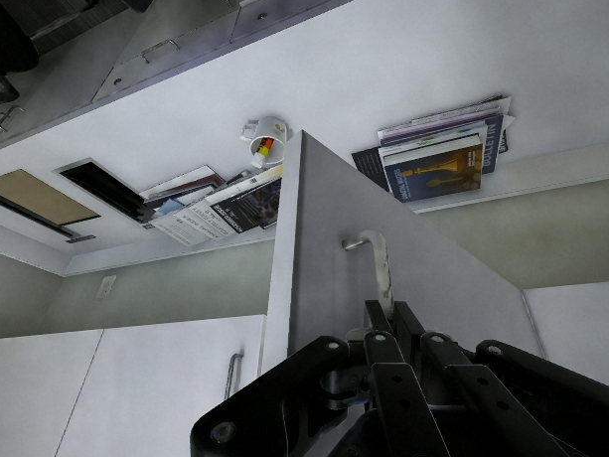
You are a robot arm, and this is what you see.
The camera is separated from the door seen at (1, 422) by 750 millimetres.
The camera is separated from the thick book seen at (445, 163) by 775 millimetres.
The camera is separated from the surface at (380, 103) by 729 millimetres.
